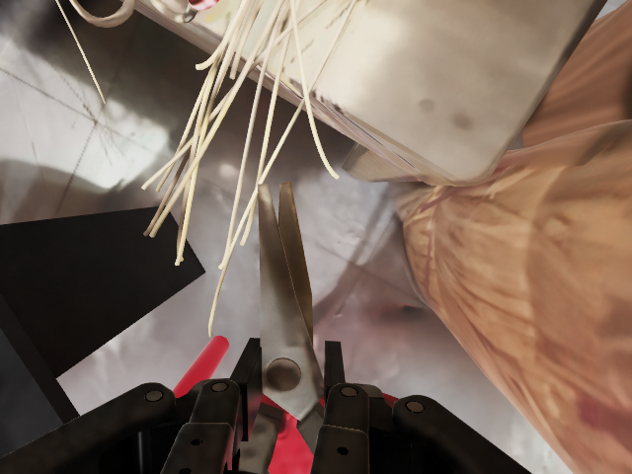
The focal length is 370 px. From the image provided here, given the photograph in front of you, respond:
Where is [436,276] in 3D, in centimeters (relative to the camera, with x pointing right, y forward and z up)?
(14.0, 43.3, -4.6)

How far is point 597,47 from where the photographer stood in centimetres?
40.9

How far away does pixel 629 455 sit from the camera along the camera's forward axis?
16.7 cm

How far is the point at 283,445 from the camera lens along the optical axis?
0.483 metres

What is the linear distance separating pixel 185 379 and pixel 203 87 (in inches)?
16.88

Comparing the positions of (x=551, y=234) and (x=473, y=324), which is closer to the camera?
(x=551, y=234)

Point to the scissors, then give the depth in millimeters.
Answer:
(293, 382), 146 millimeters

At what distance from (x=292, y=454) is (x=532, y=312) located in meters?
0.385

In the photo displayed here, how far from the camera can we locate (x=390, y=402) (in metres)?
0.492

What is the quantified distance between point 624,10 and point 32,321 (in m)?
0.612

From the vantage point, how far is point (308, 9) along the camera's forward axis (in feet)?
0.570

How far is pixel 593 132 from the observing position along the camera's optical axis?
30.8 centimetres

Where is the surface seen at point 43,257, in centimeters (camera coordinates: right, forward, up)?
(-24.2, 31.7, -1.8)

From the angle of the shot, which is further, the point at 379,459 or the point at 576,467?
the point at 576,467

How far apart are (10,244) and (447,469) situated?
349mm

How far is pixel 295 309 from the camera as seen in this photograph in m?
0.142

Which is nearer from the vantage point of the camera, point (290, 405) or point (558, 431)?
point (290, 405)

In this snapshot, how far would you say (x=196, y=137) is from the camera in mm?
176
